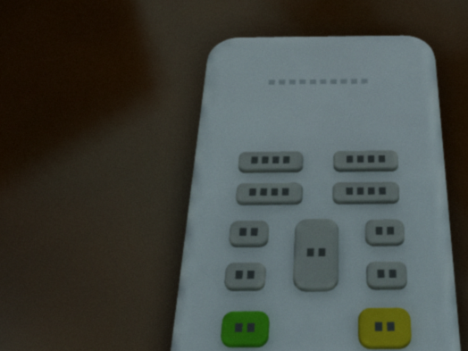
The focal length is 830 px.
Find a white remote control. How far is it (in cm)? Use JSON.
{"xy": [324, 224], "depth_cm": 16.9}
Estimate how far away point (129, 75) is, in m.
0.216
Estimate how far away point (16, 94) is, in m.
0.213
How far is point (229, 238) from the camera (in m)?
0.168
